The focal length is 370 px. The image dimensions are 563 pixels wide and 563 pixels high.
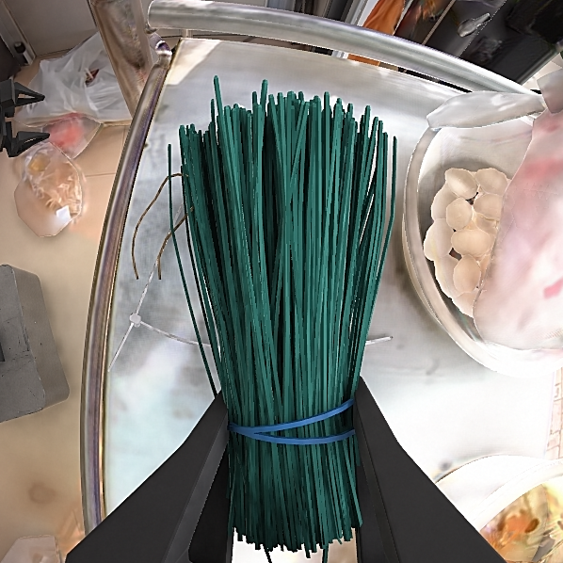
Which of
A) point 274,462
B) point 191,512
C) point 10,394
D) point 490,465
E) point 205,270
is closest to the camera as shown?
point 191,512

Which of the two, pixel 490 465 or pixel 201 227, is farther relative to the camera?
pixel 490 465

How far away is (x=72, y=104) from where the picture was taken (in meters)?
1.16

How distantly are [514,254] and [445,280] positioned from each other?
0.191ft

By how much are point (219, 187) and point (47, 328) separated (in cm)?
136.0

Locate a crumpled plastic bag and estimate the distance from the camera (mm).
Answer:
[554, 257], 100 mm

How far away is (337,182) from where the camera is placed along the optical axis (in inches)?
3.49

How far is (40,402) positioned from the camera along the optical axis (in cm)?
96.2

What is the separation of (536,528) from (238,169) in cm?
26.0

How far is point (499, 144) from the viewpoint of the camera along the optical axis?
0.17 meters

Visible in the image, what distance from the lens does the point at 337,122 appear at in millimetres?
86

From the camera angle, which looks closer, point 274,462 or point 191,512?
point 191,512

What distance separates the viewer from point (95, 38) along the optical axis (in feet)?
3.94

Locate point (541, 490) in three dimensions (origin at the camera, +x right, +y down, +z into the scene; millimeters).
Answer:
(156, 131, 157)

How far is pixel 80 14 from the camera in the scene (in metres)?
1.17

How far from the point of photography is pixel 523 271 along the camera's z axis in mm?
107

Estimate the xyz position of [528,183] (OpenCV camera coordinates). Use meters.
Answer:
(0.075, -0.030, 0.091)

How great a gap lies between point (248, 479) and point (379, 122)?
0.11 m
